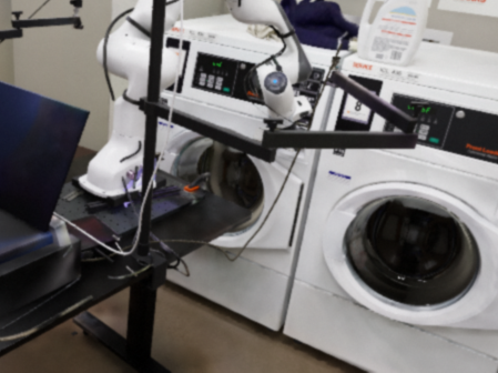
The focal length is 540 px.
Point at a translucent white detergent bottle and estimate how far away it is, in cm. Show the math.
Location: (386, 47)
Edges: (363, 11), (425, 23)
Size in the image = sqrt((425 - 363)**2 + (23 - 11)**2) = 63 px
Physical size ~ 18.5 cm
Depth = focal length * physical size / size in the image = 540 * 18.5 / 63 = 158.6 cm
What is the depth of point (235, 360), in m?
2.02
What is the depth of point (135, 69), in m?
1.33
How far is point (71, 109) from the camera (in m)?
1.08
